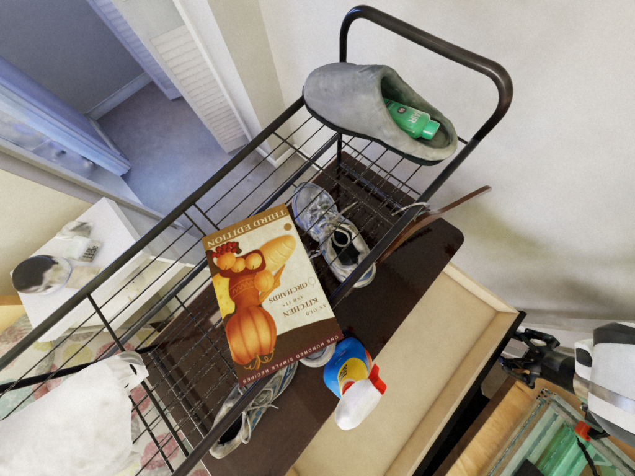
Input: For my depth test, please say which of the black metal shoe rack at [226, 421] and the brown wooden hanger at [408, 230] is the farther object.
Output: The brown wooden hanger.
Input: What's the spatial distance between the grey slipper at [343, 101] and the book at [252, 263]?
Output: About 272 mm.
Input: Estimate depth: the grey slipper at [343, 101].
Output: About 298 mm.
